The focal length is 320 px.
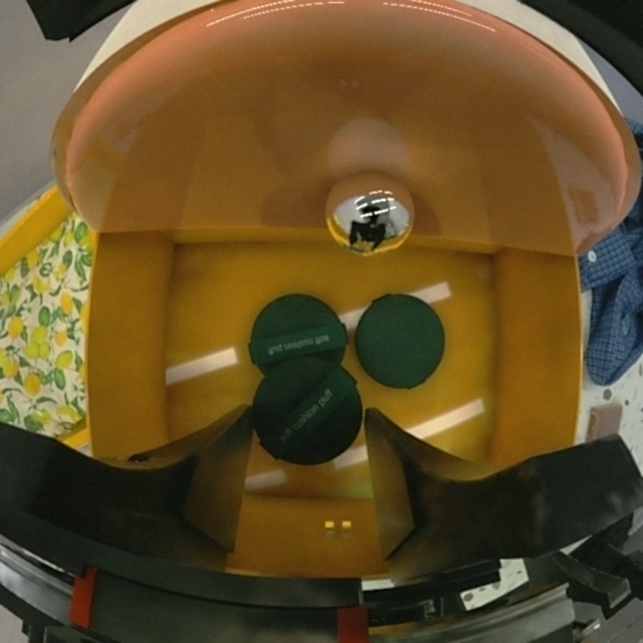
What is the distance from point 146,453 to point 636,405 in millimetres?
548

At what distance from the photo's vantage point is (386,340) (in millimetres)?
171

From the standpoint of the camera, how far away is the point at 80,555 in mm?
20

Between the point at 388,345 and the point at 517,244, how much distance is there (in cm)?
8.9

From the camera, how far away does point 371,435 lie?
0.406 ft

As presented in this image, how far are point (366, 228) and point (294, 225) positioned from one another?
4.4cm

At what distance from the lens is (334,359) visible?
169 mm

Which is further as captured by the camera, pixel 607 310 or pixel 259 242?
pixel 607 310

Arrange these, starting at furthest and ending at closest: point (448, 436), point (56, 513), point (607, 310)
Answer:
point (607, 310) → point (448, 436) → point (56, 513)

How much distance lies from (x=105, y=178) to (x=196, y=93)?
1.66 inches

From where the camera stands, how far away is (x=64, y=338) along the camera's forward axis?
0.244 metres

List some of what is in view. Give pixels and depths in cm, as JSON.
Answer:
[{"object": "green round powder puff", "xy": [315, 392], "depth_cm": 13.8}]

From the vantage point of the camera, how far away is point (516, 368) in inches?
6.20

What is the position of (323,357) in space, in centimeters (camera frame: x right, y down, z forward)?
(0.1, 1.9, 16.9)

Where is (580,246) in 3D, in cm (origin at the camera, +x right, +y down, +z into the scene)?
(10.3, -3.0, 9.4)

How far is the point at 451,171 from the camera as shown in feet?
0.204

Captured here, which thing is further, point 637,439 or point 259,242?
point 637,439

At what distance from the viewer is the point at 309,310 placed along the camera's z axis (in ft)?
0.561
